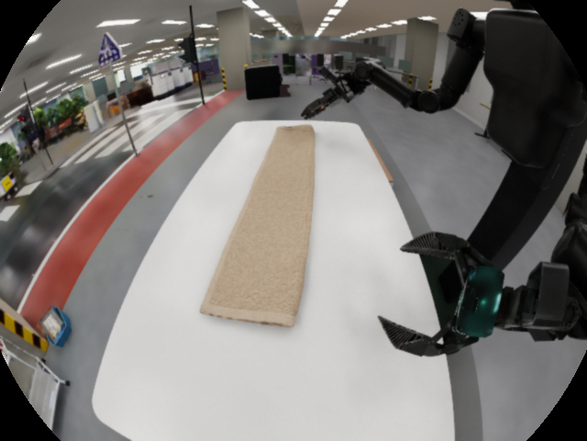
From the lens, the blue bin seen at (66, 325) is about 32.1 inches away.
The image puts the long beige towel seen at (276, 254) at a depth of 16.2 inches.
In this image, the depth of the surface at (146, 223) is roughly 64.5 inches.
The 3D distance between the surface at (260, 219) and the blue bin seen at (66, 325) comes to 67.0 inches.
The surface at (335, 98) appears at a camera distance of 28.6 inches.
The camera sees the surface at (479, 368) at a depth of 28.5 inches.
Of the surface at (260, 219) and the surface at (293, 140), the one with the larger depth is the surface at (293, 140).
The camera sees the surface at (363, 310) at a depth of 13.2 inches.
